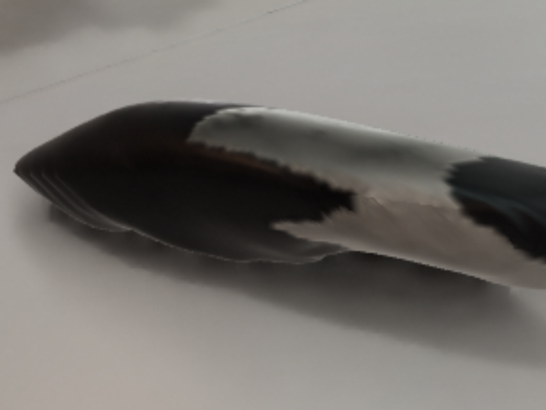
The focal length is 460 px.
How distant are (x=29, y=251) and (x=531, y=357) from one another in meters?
0.123

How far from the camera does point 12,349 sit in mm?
101

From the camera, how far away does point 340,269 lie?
0.123 metres

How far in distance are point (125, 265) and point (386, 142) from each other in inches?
2.80

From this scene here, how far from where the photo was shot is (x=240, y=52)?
19.6cm

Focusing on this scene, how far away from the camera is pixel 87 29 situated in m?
0.213

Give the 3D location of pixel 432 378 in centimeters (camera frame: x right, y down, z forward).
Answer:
(3.0, 3.5, 10.6)

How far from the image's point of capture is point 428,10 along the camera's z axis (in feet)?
0.717

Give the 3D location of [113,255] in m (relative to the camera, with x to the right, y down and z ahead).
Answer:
(-0.045, 0.014, 0.121)

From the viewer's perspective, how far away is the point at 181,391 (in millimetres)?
99

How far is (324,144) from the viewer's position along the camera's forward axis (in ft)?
0.311

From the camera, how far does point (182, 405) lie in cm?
9.7

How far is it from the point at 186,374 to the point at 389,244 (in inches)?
2.01

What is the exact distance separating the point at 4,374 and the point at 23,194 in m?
0.061

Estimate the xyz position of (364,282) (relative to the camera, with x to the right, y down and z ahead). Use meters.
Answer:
(0.020, 0.019, 0.121)

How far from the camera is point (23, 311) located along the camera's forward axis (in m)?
0.108
